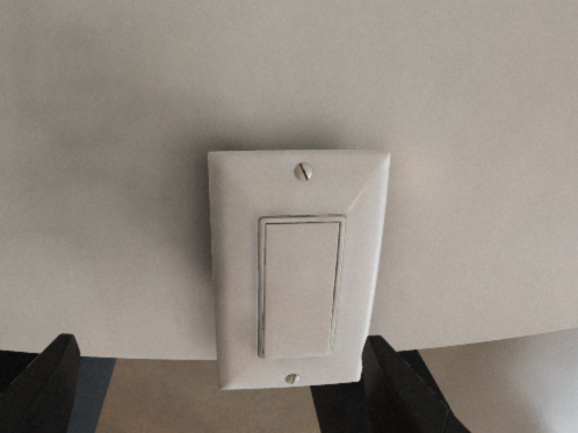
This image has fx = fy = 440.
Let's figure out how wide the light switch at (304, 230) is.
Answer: 70 millimetres
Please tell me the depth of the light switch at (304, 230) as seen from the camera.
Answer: 169 millimetres
